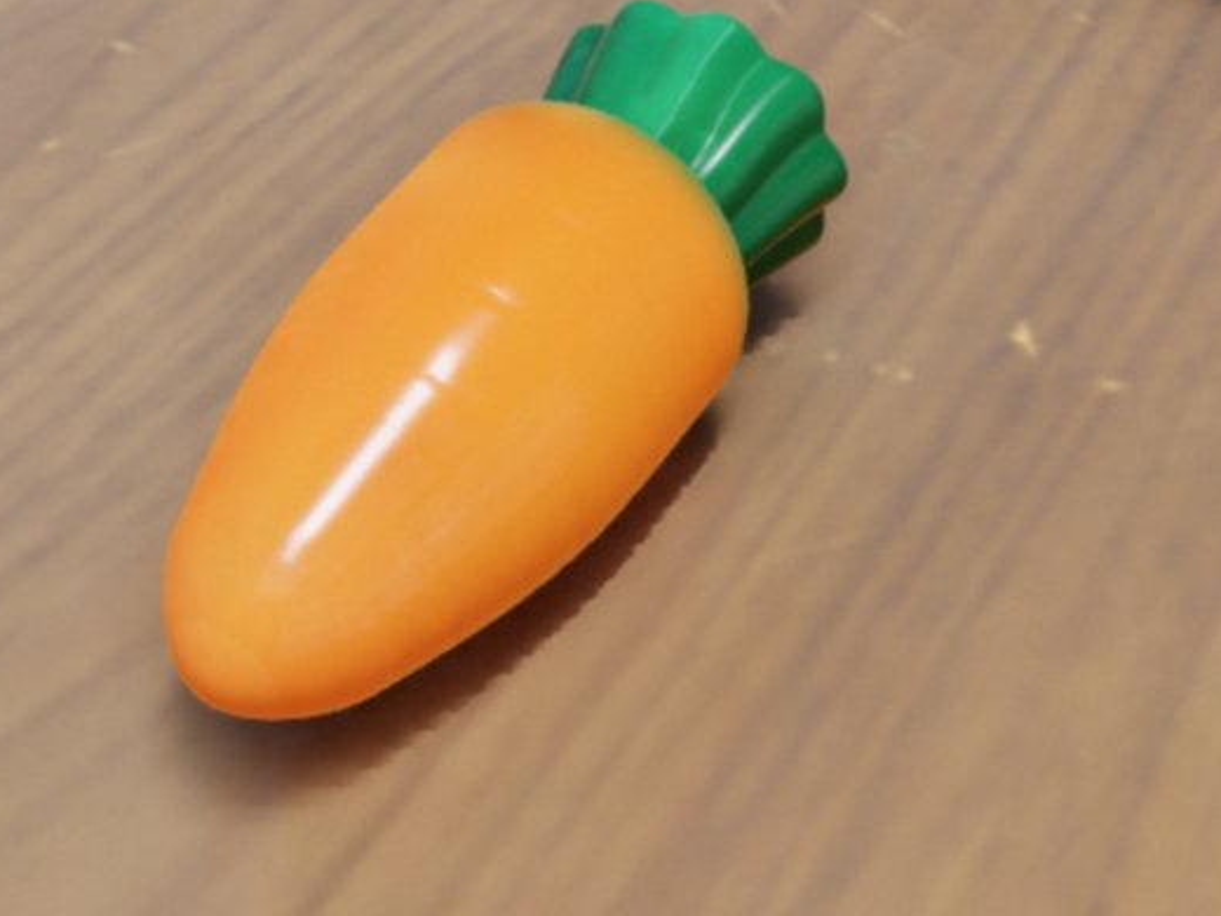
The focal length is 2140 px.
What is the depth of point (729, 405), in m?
0.242
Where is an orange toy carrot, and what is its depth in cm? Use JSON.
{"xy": [538, 353], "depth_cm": 19.7}
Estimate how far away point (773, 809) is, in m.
0.202
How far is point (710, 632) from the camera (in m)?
0.218
